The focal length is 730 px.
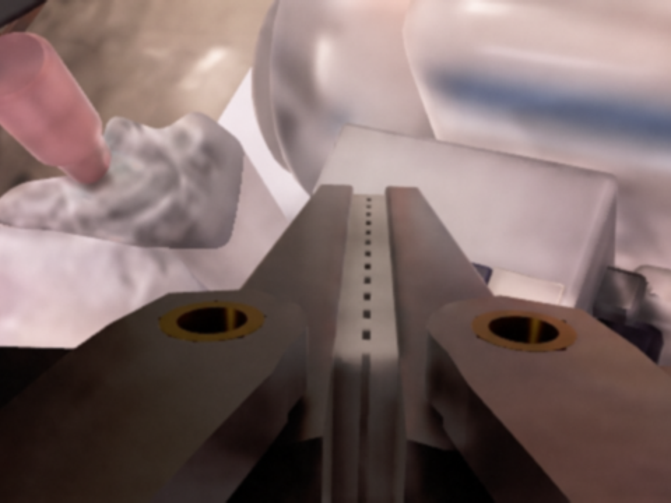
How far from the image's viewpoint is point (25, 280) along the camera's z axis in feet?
1.05

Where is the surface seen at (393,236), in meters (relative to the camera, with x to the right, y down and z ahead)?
(0.006, -0.002, 0.077)

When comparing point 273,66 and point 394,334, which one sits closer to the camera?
point 394,334

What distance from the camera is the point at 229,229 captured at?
0.35 m

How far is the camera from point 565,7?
11.5 cm

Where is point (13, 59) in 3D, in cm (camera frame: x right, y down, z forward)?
(-12.4, -7.4, 28.6)

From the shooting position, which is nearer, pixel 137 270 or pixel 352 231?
pixel 352 231

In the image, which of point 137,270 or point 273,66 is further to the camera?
point 137,270

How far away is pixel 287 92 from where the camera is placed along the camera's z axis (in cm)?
19.8

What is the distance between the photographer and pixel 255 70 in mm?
235

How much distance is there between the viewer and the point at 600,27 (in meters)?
0.11

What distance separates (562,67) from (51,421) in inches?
4.10

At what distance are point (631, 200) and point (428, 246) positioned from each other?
0.257 ft

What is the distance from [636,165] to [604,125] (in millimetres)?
12

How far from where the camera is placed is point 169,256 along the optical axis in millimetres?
327

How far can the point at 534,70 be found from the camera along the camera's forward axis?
0.12 meters

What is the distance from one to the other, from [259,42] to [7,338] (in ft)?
0.56
